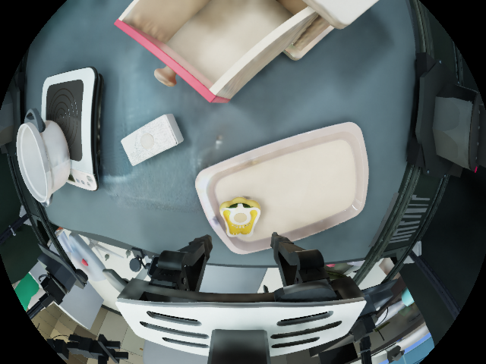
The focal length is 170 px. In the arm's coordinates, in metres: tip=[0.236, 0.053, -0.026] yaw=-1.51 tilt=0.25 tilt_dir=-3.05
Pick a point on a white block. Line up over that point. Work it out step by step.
White block: pixel (161, 138)
Where the gripper would land: (241, 222)
Error right in the picture ≈ -0.089 m
Error up in the picture ≈ 0.106 m
Picture right, in the arm's axes = (cos(yaw), sin(yaw)) = (cos(-1.51), sin(-1.51)) = (0.061, -0.998)
Picture up, in the arm's axes = (-sin(yaw), cos(yaw)) = (0.998, 0.061)
Move = error right × picture right + error up × picture up = -0.089 × (0.061, -0.998) + 0.106 × (0.998, 0.061) = (0.100, 0.095) m
New position = tip + move = (0.236, 0.053) + (0.100, 0.095) = (0.336, 0.148) m
Length of the move = √(0.100² + 0.095²) = 0.138 m
Lined up to begin with (within 0.02 m)? 0.138 ≥ 0.02, so no
